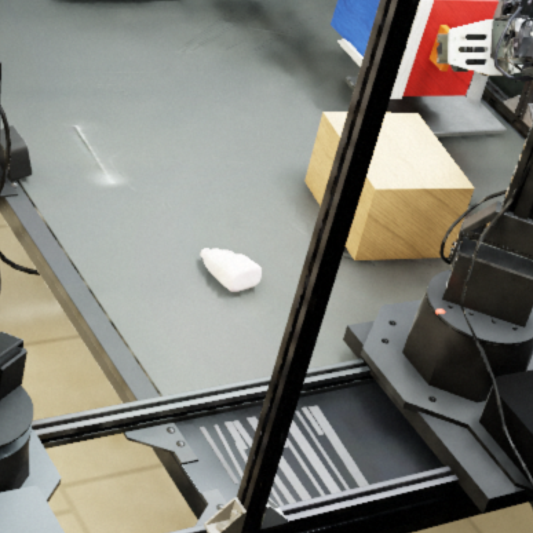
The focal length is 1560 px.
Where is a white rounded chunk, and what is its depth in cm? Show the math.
Location: (243, 273)
Edge pixels: (207, 250), (254, 285)
Apparent size = √((254 − 207)² + (285 − 250)²) = 59 px
Physical size ≈ 6.5 cm
Distance from the camera = focal length × physical size ÷ apparent size = 1560 × 6.5 ÷ 59 = 171.9 cm
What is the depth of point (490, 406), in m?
1.533
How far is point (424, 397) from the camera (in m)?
1.558
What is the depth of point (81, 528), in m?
2.397
